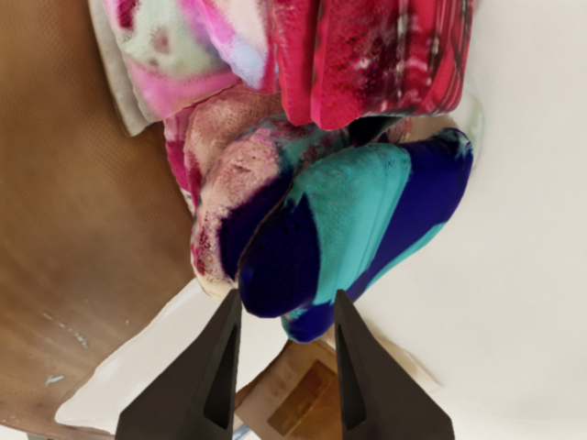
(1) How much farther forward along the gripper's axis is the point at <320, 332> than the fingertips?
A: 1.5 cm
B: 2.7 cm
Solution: A
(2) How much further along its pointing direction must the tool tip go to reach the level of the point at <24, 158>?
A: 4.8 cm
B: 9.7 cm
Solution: A
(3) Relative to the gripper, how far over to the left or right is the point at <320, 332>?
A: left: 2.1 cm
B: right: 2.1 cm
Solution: B
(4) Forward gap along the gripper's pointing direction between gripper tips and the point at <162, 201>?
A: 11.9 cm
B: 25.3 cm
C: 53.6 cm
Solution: A
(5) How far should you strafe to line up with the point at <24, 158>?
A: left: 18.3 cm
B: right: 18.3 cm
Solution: A
